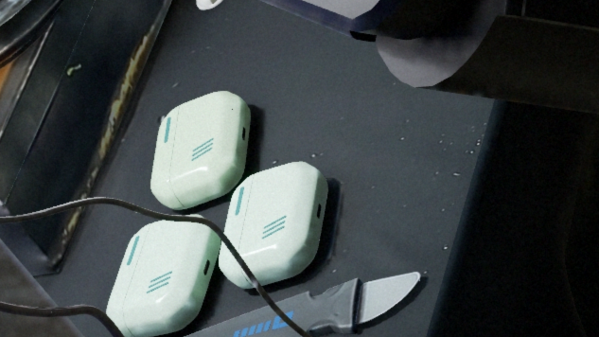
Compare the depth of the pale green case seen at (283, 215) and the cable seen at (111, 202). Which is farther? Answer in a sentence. For the pale green case seen at (283, 215) versus the cable seen at (111, 202), the deeper object is the pale green case.
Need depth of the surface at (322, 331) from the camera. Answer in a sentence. The camera sees the surface at (322, 331) at a depth of 110 centimeters.
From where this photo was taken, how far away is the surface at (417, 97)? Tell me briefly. The surface at (417, 97) sits 118 centimeters from the camera.
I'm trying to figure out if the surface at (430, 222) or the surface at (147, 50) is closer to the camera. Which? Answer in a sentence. The surface at (430, 222) and the surface at (147, 50) differ in depth, and the closer of them is the surface at (430, 222).
